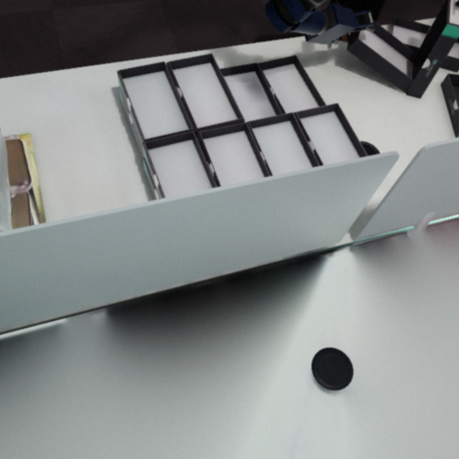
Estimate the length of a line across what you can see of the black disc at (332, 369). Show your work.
True size ≈ 7.5 cm
Opposite edges: (332, 347), (332, 390)
Apparent size = 390 - 347 = 43 px
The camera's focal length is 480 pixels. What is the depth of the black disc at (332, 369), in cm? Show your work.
Distance from the camera = focal length × true size / apparent size = 480 × 7.5 / 43 = 83.7 cm
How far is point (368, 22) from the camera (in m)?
1.06
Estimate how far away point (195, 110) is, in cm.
101.9
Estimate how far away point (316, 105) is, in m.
1.12
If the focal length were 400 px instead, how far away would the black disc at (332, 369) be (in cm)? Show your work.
Distance from the camera = focal length × true size / apparent size = 400 × 7.5 / 43 = 69.8 cm
